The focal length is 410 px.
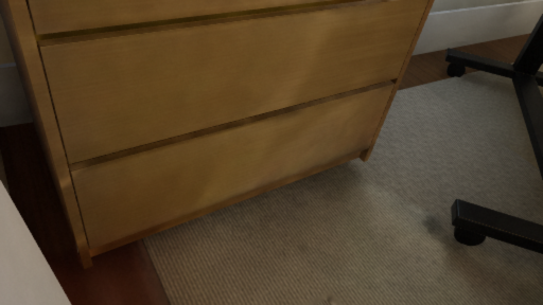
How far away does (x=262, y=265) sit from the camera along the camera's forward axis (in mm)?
947

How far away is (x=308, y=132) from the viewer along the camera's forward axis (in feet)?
3.161

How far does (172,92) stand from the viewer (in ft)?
2.223

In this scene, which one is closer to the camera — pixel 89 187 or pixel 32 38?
pixel 32 38

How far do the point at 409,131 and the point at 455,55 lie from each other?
0.541 m

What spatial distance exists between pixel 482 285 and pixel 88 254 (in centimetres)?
90.1

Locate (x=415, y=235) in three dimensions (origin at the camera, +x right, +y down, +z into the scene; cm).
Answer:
(37.9, 21.9, 108.9)

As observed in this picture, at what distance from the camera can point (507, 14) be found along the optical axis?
2131 mm

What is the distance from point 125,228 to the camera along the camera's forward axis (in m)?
0.828

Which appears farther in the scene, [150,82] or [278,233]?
[278,233]

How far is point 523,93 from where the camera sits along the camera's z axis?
1.570m

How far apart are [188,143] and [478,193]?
3.068 ft

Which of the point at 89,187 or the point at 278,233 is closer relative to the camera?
the point at 89,187

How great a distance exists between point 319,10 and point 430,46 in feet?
4.591

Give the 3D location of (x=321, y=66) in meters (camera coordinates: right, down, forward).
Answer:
(0.102, -0.175, 0.839)

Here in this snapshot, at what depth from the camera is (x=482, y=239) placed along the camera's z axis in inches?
41.98

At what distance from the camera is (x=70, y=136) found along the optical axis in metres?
0.626
